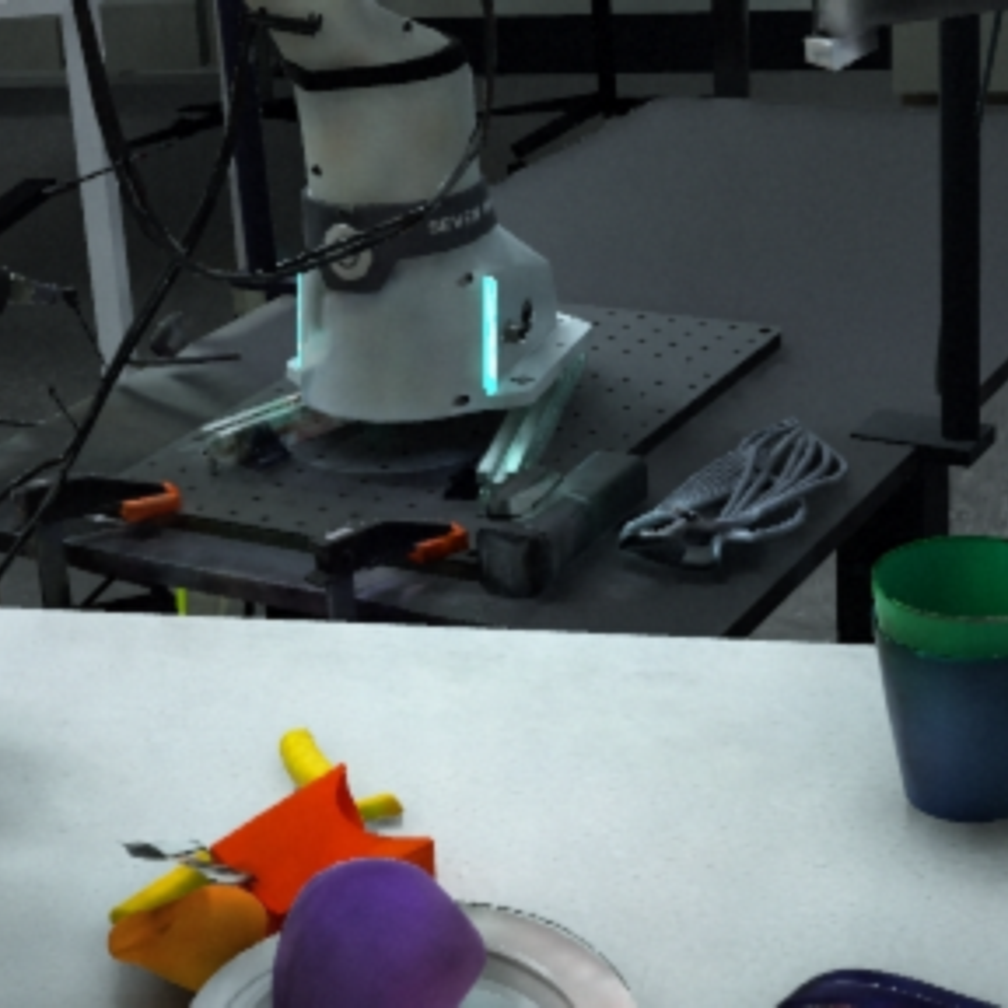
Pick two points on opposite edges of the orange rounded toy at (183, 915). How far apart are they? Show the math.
Physical span ≈ 5.1 cm
Edges: (133, 912), (265, 922)
Span in pixels = √((265 - 133)² + (922 - 912)²) = 132 px
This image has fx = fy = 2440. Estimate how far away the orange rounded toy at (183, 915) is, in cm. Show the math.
Distance = focal length × physical span / span in pixels = 2440 × 5.1 / 132 = 94.3 cm
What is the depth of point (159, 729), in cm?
109.4
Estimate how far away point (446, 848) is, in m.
0.981
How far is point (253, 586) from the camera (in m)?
1.491
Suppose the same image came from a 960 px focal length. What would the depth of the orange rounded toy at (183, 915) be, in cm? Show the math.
Distance = focal length × physical span / span in pixels = 960 × 5.1 / 132 = 37.1 cm
